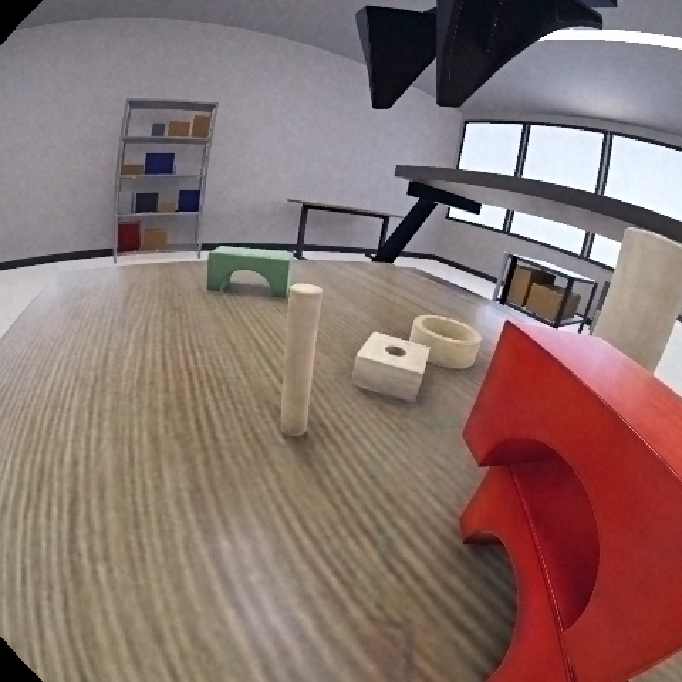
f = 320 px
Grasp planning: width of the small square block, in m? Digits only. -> 0.028
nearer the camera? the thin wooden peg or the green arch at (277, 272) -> thin wooden peg
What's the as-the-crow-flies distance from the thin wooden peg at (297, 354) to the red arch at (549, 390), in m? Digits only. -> 0.065
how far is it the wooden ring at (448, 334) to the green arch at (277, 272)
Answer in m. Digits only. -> 0.123
